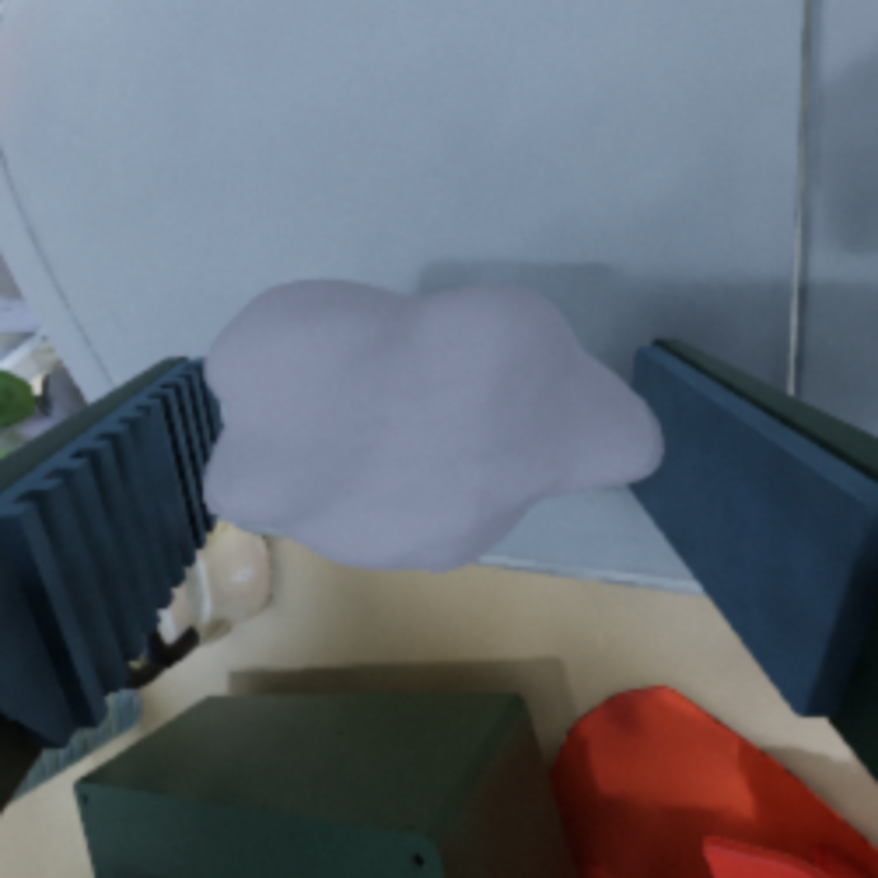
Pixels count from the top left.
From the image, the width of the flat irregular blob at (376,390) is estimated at 4 centimeters.
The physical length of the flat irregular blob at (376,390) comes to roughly 6 centimeters.
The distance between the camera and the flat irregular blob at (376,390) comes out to 7 centimeters.
